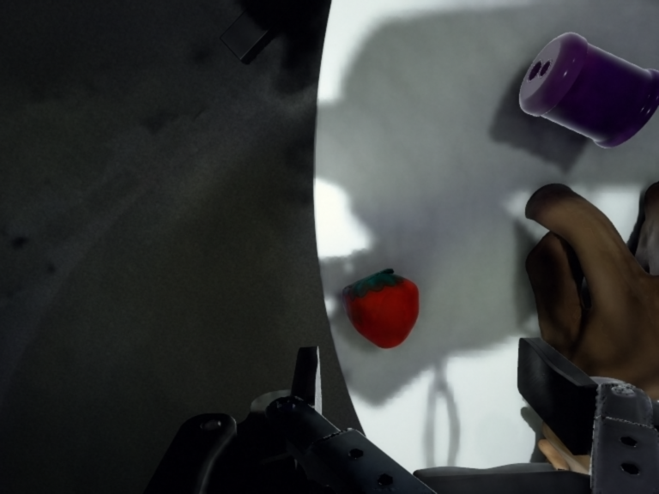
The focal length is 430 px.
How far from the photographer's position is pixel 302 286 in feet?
3.464

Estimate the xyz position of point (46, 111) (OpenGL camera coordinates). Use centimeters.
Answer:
(-64.1, 30.6, -97.0)

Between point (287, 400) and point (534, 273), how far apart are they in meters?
0.224

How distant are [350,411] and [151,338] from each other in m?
0.546

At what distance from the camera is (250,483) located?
4.13 inches

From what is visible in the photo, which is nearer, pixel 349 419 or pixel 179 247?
pixel 179 247

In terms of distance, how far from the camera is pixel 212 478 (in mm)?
103

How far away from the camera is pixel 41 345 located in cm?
108.5

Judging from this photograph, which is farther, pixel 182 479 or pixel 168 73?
pixel 168 73

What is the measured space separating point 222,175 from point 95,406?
2.298 ft

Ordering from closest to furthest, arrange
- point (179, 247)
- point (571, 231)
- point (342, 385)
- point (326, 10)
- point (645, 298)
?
1. point (645, 298)
2. point (571, 231)
3. point (326, 10)
4. point (179, 247)
5. point (342, 385)

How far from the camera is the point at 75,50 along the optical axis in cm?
94.4

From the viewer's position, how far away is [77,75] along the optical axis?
0.954 metres

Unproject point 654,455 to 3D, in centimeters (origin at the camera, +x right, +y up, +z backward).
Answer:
(6.2, -4.0, -8.2)

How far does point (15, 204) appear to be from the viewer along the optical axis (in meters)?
1.012

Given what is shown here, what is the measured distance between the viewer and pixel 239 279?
41.39 inches

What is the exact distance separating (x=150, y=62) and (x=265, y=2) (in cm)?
29.4

